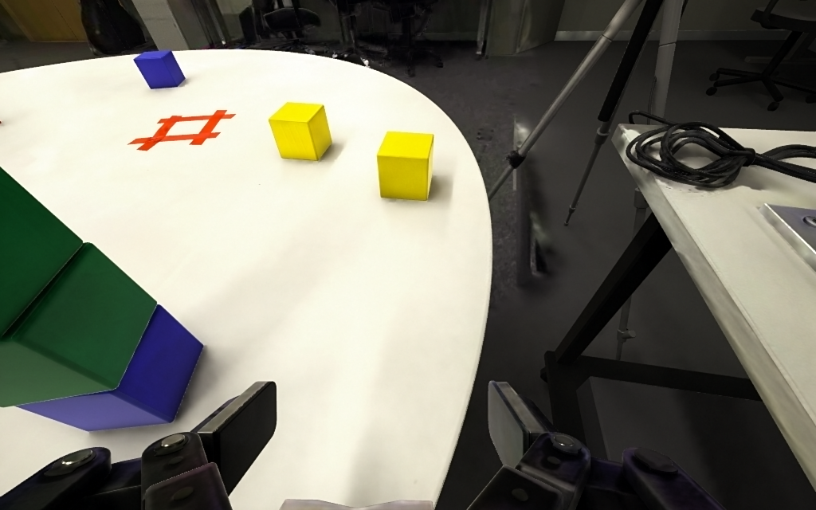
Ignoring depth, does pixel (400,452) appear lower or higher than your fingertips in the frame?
In the frame, pixel (400,452) appears lower than the fingertips.
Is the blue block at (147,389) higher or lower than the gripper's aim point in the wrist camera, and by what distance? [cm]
1.2 cm down relative to the gripper axis.
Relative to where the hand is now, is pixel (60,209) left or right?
My answer: left.
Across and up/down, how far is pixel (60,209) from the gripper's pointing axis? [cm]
The in-plane displacement from the gripper axis to pixel (60,209) amounts to 35.7 cm left and 10.3 cm up.
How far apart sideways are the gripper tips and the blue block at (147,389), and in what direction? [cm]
Approximately 12.8 cm left.
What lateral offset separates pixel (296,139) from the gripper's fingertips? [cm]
12.1 cm left or so.
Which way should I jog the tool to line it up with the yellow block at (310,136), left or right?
Left, no doubt.
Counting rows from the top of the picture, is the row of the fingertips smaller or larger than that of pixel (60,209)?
The row number is larger for the fingertips.
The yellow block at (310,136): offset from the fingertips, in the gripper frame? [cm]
You'd move 10.2 cm left, 19.1 cm up and 22.1 cm forward.
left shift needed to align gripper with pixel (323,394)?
yes
